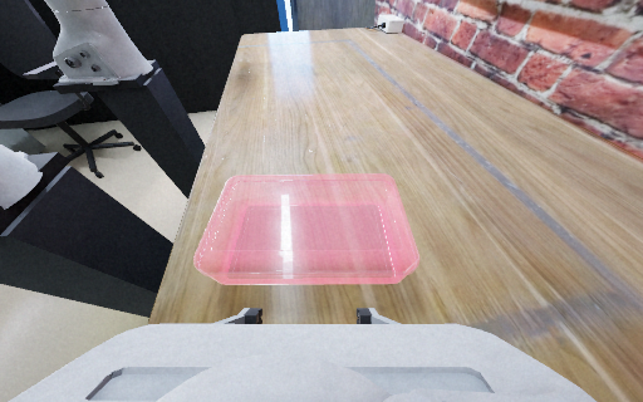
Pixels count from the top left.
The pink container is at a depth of 17.9 centimeters.
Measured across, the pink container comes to 11.9 centimeters.
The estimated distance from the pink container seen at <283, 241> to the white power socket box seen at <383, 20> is 118.2 centimeters.
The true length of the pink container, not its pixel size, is 19.7 centimeters.
